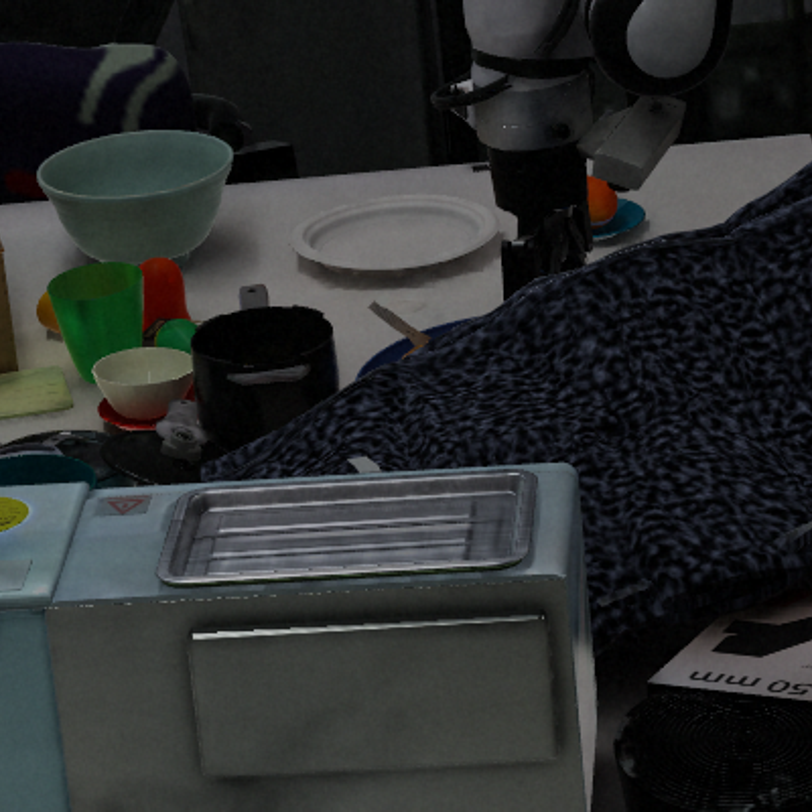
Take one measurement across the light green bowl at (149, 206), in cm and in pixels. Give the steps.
Real size ≈ 14.4 cm
Edge pixels: (49, 197), (220, 197)
Apparent size = 220 − 49 = 171 px
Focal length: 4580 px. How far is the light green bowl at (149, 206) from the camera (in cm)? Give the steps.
Distance = focal length × real size ÷ apparent size = 4580 × 14.4 ÷ 171 = 385.7 cm
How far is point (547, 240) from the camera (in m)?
3.460
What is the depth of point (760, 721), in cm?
289.3
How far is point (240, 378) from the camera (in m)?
3.444
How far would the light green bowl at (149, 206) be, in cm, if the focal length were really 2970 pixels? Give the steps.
Distance = focal length × real size ÷ apparent size = 2970 × 14.4 ÷ 171 = 250.1 cm
